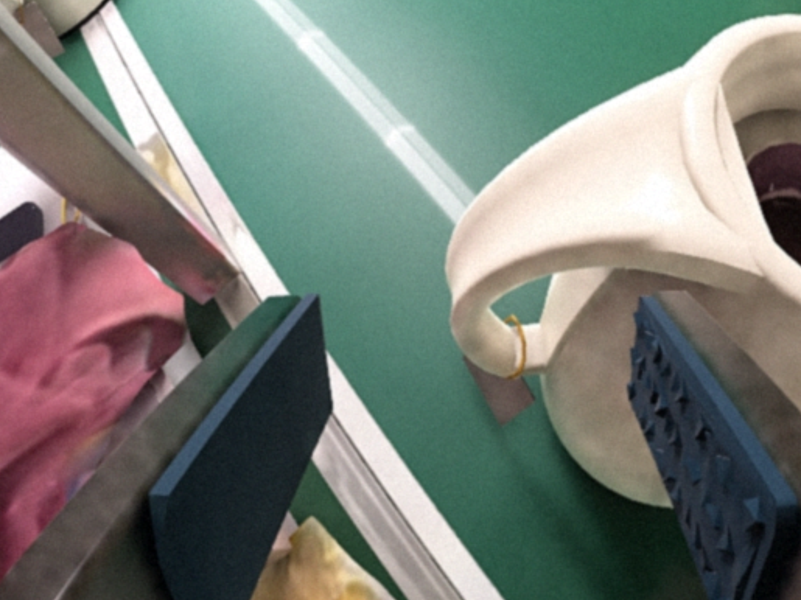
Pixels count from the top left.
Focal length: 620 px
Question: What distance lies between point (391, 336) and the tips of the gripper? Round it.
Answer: 9 inches in a straight line.

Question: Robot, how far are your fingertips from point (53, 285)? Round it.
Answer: 8 inches in a straight line.

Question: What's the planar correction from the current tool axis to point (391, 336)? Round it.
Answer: You'd move 2 inches to the left and 3 inches down.

